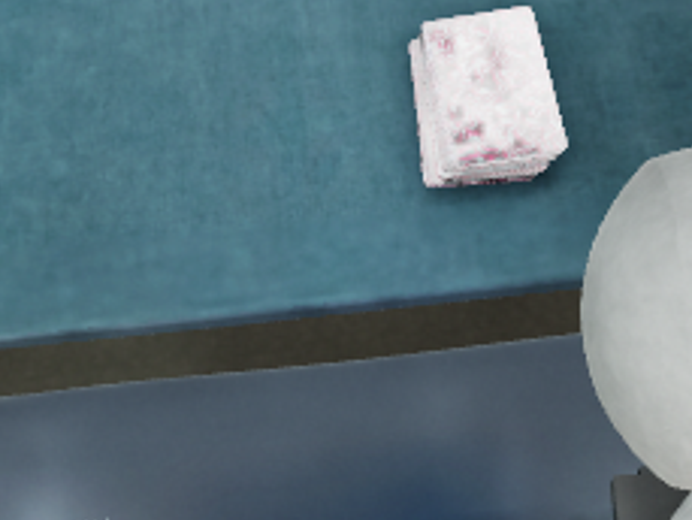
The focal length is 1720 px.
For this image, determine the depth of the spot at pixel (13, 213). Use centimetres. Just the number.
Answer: 90.2
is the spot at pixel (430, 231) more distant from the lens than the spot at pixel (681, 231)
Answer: Yes.
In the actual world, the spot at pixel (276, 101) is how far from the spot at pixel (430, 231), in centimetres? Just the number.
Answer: 11.4
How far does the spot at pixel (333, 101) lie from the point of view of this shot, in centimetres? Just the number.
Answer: 92.3
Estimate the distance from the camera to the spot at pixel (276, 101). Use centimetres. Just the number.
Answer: 92.4
